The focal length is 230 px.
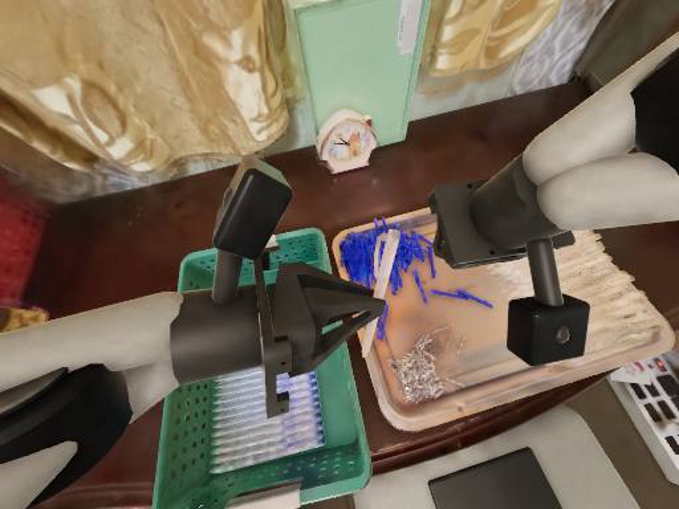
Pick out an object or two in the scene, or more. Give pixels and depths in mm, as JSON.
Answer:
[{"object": "green basket", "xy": [167, 489], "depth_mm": 227}, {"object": "pale pink alarm clock", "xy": [349, 147], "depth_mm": 457}, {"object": "pen", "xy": [259, 430], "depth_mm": 291}, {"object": "shallow rectangular tray", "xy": [492, 359], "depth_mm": 314}]

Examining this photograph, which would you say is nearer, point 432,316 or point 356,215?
point 432,316

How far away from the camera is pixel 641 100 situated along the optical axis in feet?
0.336

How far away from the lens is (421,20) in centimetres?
34.7

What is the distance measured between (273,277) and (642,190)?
388mm

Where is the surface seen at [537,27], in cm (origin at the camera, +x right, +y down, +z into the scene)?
(35.8, -41.1, 41.5)

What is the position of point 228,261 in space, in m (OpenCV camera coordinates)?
(-0.060, 0.004, 0.125)

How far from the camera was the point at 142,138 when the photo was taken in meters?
0.424

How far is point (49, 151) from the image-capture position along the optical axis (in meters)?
0.382

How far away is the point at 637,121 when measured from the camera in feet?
0.349

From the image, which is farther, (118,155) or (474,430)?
(118,155)

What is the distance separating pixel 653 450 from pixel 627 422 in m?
0.057

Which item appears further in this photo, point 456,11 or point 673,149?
point 456,11

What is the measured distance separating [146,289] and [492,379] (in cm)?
56.3

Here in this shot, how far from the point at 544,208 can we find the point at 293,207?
400 millimetres

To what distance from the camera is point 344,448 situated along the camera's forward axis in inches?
10.85

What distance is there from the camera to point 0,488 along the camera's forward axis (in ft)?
0.256

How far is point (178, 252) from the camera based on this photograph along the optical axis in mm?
437
